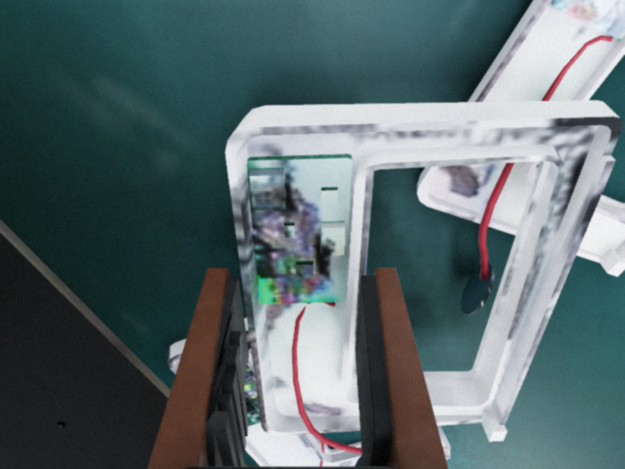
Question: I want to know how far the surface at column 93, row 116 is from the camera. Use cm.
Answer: 12.8

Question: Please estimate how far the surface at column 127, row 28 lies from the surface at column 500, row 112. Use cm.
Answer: 7.4

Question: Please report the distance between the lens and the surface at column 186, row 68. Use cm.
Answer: 12.3

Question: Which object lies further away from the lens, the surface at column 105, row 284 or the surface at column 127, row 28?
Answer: surface at column 105, row 284

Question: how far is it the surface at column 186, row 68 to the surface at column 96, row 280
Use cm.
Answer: 6.6

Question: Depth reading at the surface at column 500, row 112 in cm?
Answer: 9.8

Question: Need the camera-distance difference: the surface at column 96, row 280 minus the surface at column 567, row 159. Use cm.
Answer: 5.0

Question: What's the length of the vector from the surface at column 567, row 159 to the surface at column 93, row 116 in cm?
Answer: 9.7

